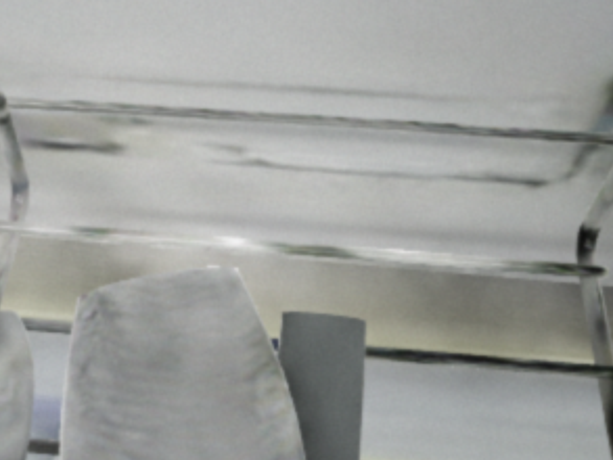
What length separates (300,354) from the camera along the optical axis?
0.180 meters

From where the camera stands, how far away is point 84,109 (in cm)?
18.8

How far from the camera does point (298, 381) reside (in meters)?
0.178

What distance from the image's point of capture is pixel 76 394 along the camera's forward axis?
0.173 meters

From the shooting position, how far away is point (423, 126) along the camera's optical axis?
190mm

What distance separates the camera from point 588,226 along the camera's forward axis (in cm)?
20.8

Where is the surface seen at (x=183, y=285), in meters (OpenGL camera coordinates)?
(-0.026, -0.011, -0.182)

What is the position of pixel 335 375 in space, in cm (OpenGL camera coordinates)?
(0.5, -2.9, -17.8)

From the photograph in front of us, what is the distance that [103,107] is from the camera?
18.8 cm

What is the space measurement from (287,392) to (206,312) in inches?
0.90

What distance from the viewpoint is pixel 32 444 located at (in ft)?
0.573

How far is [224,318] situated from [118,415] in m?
0.028

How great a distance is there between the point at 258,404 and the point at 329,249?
0.156 ft

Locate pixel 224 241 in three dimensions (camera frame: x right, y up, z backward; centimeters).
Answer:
(-1.9, -0.3, -20.5)

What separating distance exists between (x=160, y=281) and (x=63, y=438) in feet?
0.119

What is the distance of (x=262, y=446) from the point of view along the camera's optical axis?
166mm

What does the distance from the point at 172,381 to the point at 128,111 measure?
2.33 inches

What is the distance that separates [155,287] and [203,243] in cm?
2.6
